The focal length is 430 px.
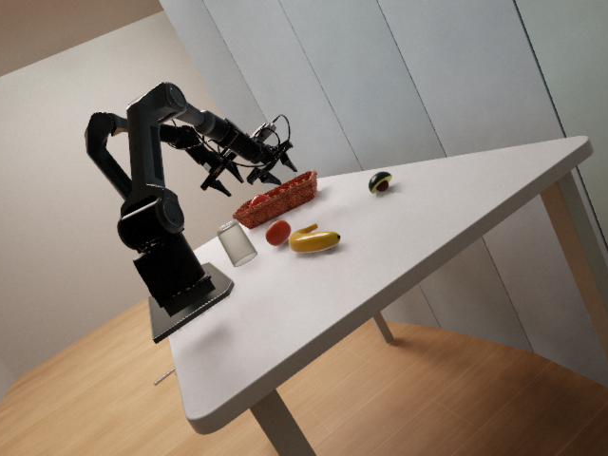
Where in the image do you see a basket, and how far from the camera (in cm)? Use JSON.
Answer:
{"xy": [308, 182], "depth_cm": 129.9}

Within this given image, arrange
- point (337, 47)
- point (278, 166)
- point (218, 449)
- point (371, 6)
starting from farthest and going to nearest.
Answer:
point (278, 166)
point (218, 449)
point (337, 47)
point (371, 6)

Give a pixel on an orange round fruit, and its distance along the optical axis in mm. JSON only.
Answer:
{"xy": [276, 237], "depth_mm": 981}

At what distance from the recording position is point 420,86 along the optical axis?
1168 millimetres

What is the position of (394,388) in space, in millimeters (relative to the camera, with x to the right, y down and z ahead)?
(323, 573, 1550)

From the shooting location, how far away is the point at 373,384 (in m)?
1.63

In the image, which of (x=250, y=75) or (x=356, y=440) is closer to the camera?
(x=356, y=440)

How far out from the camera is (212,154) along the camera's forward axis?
1368mm

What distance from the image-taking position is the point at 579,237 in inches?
28.90

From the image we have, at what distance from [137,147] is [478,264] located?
3.542 feet

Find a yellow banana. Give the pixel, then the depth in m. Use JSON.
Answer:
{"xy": [304, 245], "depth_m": 0.822}

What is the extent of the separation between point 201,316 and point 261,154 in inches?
19.58

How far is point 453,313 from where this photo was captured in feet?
5.32

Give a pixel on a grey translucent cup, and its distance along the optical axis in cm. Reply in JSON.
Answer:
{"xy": [244, 254], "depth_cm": 101.9}

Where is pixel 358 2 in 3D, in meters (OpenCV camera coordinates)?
(0.149, -0.618, 1.184)

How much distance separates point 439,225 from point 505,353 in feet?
3.31

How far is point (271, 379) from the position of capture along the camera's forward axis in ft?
1.64

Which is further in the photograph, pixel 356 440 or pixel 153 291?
pixel 356 440

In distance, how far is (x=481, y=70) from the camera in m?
0.95

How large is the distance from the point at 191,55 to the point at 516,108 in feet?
5.34

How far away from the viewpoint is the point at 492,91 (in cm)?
95.2
